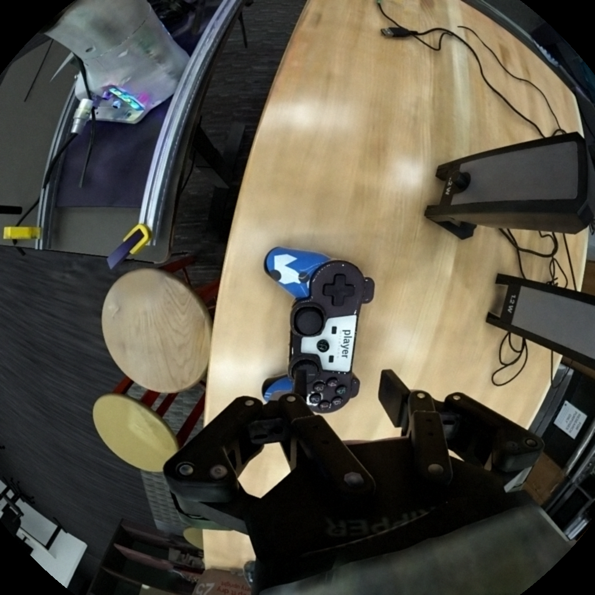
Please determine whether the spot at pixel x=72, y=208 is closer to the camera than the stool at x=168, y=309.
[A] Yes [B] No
[A]
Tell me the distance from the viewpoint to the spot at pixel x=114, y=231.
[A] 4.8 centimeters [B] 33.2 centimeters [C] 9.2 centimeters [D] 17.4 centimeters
[B]
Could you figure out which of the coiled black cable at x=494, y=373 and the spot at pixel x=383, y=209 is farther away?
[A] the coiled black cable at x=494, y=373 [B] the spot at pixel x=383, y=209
[A]
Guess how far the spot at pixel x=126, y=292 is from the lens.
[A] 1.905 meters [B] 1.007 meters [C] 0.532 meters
[C]
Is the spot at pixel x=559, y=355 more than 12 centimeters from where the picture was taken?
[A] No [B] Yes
[B]
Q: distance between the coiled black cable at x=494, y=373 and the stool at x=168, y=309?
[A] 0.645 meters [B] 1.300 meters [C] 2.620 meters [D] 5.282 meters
[A]
